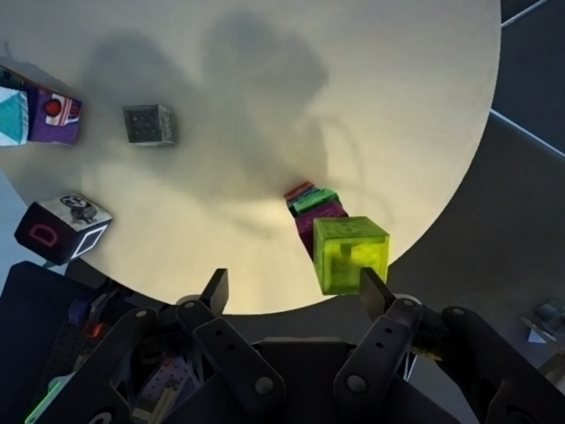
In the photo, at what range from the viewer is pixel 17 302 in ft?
1.72

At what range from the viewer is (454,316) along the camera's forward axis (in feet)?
0.32

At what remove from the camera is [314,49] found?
1.325 feet

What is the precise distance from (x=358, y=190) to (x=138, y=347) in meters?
0.43

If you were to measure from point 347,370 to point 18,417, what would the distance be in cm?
96.7

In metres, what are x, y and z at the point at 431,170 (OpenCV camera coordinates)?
(0.287, -0.081, 0.456)

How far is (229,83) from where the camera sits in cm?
41.0

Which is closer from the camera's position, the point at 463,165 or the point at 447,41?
the point at 447,41

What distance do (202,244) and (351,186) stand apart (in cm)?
31.4

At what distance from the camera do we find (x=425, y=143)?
0.44 meters

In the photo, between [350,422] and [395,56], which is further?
[395,56]

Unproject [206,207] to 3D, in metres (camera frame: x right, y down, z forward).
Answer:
(-0.147, -0.009, 0.454)

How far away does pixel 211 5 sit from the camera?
1.263ft

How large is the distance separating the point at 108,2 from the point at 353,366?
0.58m

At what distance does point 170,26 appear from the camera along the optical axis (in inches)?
15.31

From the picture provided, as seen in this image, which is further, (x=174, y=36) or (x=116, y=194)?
(x=116, y=194)

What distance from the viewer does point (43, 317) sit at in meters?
0.53
